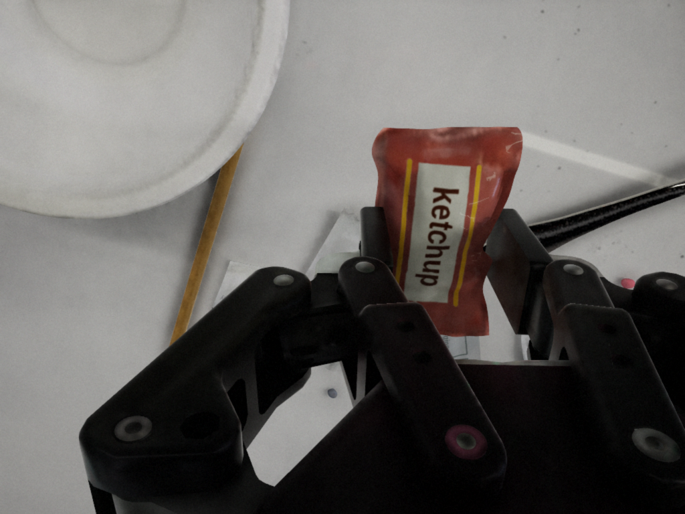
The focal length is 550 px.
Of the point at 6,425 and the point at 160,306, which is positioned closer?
the point at 160,306

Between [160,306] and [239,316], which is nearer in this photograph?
[239,316]

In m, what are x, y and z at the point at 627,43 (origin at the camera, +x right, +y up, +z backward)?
(0.122, 0.091, -0.237)

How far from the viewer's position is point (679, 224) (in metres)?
0.274

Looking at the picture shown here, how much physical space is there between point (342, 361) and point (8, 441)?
303 millimetres

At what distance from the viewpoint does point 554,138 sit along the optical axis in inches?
10.04

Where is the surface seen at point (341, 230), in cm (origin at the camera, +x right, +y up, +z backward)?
(0.0, 1.3, -26.9)

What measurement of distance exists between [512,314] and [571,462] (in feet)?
0.233

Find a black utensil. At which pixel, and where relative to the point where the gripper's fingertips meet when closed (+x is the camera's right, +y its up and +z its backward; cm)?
(564, 225), offset (7.9, 0.9, -9.4)

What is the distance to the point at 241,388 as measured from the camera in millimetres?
106

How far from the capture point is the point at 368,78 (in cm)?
24.3

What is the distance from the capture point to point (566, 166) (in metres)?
0.261

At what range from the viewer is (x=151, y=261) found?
0.283 m

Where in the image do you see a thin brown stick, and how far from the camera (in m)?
(180, 326), 0.293 m

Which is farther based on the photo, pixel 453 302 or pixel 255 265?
pixel 255 265

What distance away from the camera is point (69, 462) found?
346 mm

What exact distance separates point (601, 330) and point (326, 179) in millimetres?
181

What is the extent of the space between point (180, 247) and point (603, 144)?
0.688ft

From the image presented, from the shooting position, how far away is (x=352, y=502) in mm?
73
